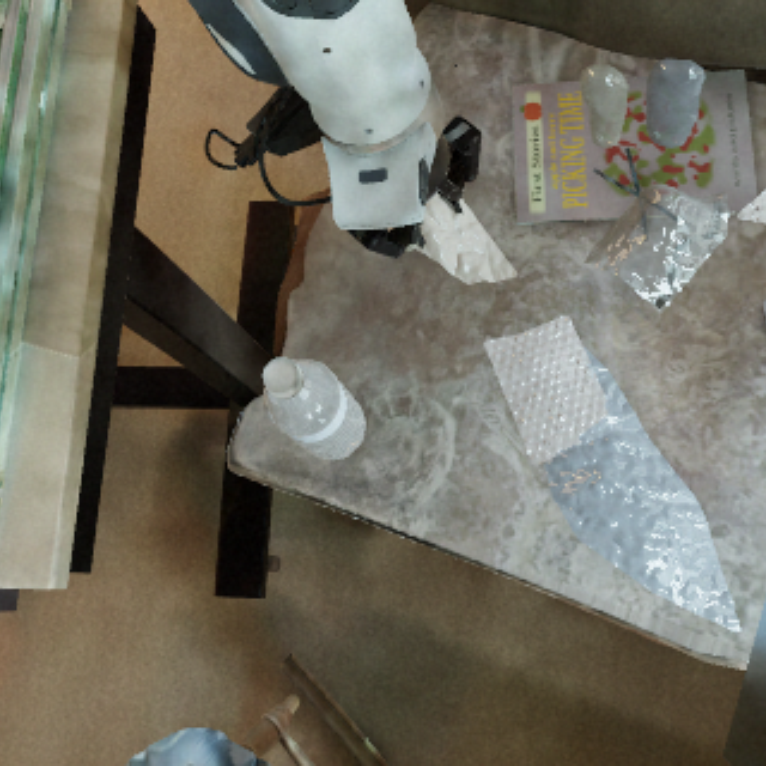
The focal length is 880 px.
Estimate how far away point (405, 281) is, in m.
0.88
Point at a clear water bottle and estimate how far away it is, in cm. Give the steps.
Location: (336, 422)
Edge pixels: (291, 437), (343, 385)
Apparent size = sqrt((343 - 291)^2 + (437 - 385)^2) = 74 px
Actual size ≈ 6.0 cm
Depth = focal length * actual size / apparent size = 880 * 6.0 / 74 = 71.4 cm
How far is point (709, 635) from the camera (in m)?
0.77
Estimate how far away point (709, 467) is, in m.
0.80
